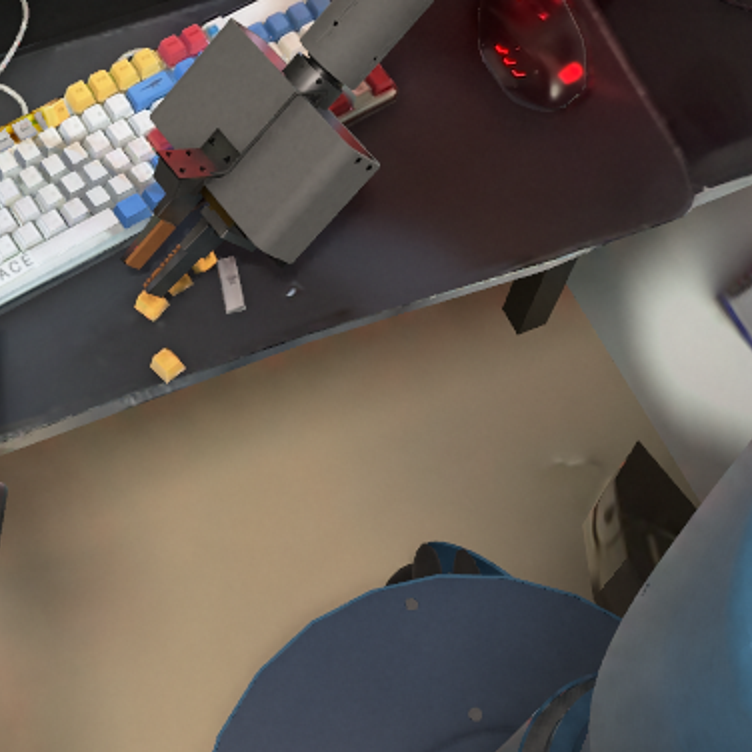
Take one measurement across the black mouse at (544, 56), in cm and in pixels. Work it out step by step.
Physical size: about 7.5 cm
Edge pixels: (482, 56), (586, 56)
Size in pixels = 586 - 482 = 104 px
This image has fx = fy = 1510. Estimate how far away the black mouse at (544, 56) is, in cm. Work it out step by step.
Distance from the camera = focal length * physical size / size in pixels = 1510 * 7.5 / 104 = 108.9 cm
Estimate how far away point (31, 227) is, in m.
1.029
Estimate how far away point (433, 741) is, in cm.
134.5
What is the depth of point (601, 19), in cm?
114.8
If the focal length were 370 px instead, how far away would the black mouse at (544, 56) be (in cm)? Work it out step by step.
Distance from the camera = focal length * physical size / size in pixels = 370 * 7.5 / 104 = 26.7 cm
